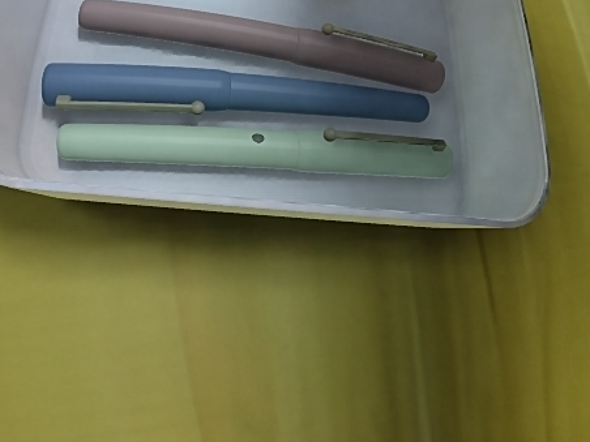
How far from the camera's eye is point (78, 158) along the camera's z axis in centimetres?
14.1

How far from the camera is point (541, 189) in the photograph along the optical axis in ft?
0.48

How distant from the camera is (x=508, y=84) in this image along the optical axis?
0.543 feet

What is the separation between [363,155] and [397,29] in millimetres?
70

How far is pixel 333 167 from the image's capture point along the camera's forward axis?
164 mm

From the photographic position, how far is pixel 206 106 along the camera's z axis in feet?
0.50

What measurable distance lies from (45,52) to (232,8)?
0.07 meters

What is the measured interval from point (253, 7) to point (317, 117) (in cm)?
5.1

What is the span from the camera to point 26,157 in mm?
143

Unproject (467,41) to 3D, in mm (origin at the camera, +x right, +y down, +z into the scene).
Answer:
(74, -77, 189)

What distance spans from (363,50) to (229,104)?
55 mm

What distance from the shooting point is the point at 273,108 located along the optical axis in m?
0.16

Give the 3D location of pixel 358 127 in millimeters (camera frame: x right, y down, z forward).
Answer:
(24, -36, 181)

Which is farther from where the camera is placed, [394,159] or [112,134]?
[394,159]

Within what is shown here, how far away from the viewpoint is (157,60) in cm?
16.1

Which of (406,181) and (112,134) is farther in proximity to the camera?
(406,181)

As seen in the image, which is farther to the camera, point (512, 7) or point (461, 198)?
point (461, 198)
